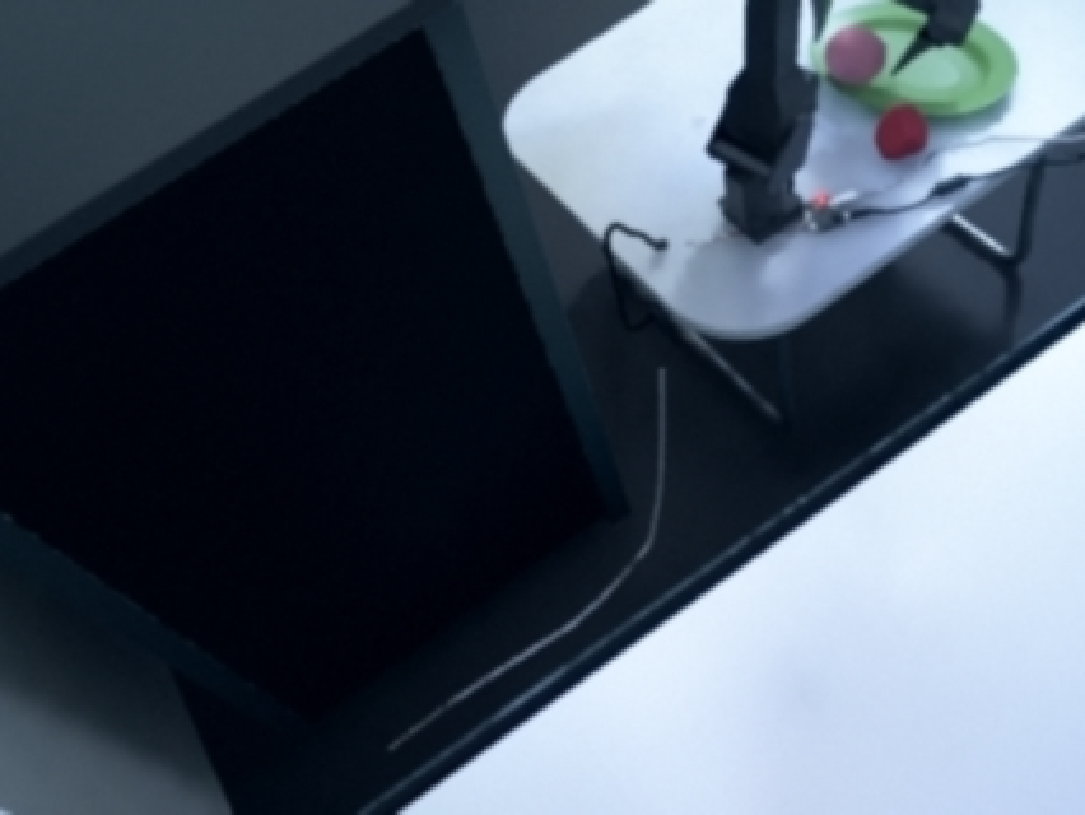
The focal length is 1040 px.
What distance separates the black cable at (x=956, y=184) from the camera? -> 105.5 cm.
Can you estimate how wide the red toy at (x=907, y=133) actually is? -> 5.5 cm.
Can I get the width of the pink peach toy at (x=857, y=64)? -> 6.6 cm.
